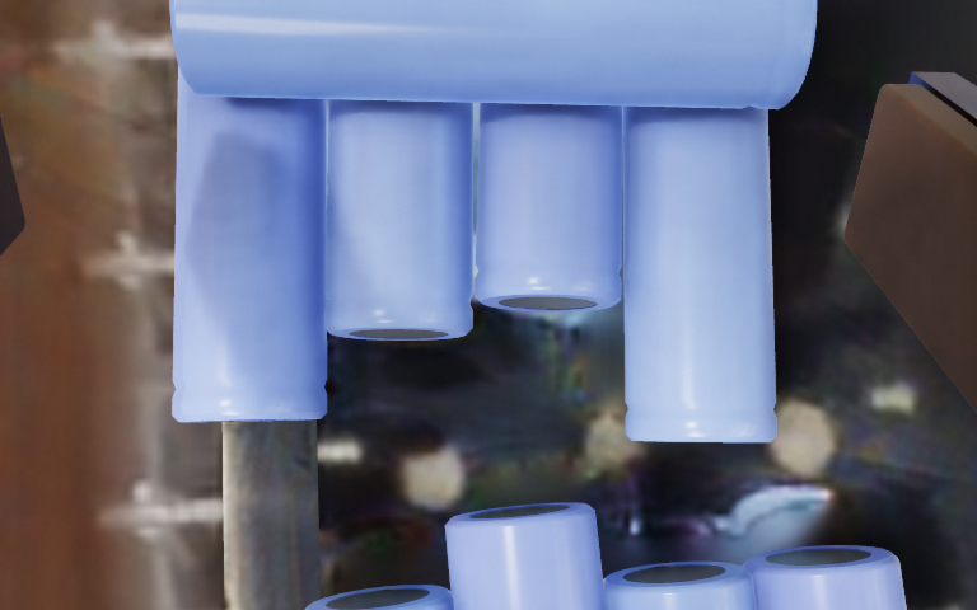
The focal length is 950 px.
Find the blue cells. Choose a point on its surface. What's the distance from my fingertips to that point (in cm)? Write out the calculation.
Where the fingertips would meet: pixel (441, 156), depth ~ 8.3 cm
Blue cells: pixel (375, 254), depth ~ 11.1 cm
Forward = object depth - fingertip depth = 11.1 - 8.3 = 2.8 cm
Right of the fingertips ~ -0.9 cm
Down from the fingertips ~ 0.7 cm
Straight-line distance = sqrt(forward**2 + right**2 + down**2) = sqrt(2.8**2 + (-0.9)**2 + 0.7**2) = 3.0 cm
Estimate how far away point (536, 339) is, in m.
0.128
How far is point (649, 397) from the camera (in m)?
0.114
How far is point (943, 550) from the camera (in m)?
0.127
